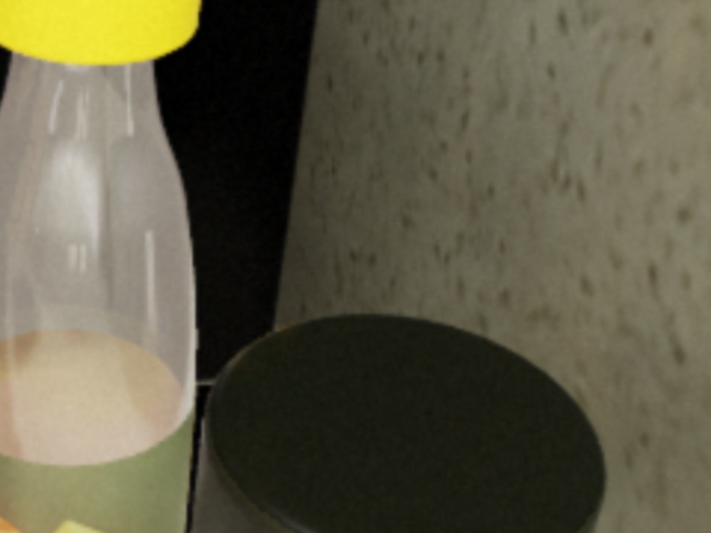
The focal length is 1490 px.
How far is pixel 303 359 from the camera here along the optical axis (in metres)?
0.122

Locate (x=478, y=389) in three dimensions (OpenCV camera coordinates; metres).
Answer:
(0.010, 0.010, 0.122)

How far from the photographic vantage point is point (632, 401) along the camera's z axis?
281mm

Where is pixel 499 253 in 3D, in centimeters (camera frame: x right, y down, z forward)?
(3.1, -0.3, 33.0)

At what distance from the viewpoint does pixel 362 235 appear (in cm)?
40.8

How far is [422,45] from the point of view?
1.187 feet

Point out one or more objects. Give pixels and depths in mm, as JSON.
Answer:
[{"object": "bottle", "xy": [324, 504], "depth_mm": 108}]

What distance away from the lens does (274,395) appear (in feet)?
0.386

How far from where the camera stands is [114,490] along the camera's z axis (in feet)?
0.823

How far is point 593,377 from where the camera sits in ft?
0.966

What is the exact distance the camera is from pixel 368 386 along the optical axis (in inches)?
4.74
